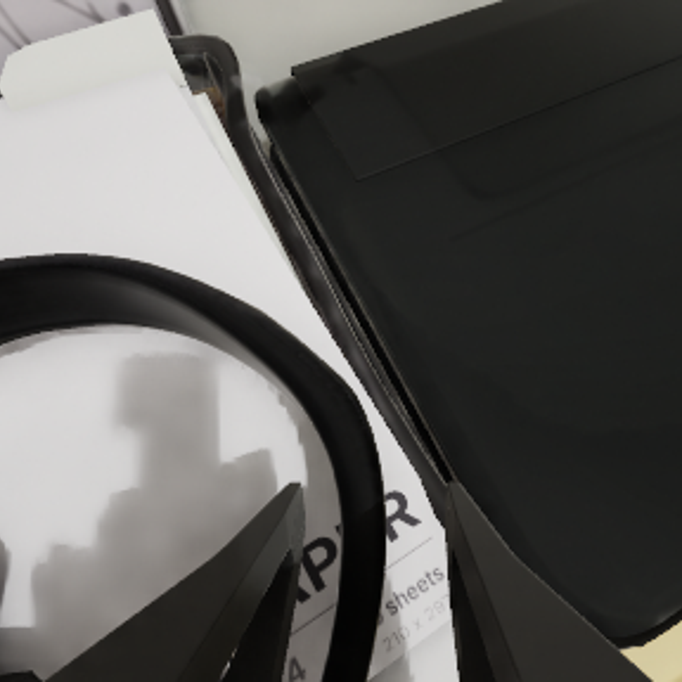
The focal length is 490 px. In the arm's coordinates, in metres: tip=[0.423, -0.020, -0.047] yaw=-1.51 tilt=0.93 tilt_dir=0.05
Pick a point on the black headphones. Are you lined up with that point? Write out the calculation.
Black headphones: pixel (8, 309)
Going straight down, the gripper lands at: (375, 504)
Gap right in the picture: about -0.119 m
Gap up in the picture: about 0.060 m
Picture right, in the arm's axes = (cos(yaw), sin(yaw)) = (cos(-1.51), sin(-1.51)) = (0.061, -0.998)
Picture up, in the arm's axes = (-sin(yaw), cos(yaw)) = (0.998, 0.061)
Move = gap right * picture right + gap up * picture up = -0.119 * (0.061, -0.998) + 0.060 * (0.998, 0.061) = (0.053, 0.122) m
Goal = tip + move = (0.423, -0.020) + (0.053, 0.122) = (0.476, 0.102) m
Length of the move = sqrt(0.053^2 + 0.122^2) = 0.133 m
Lined up (within 0.02 m)? 0.133 >= 0.02, so no
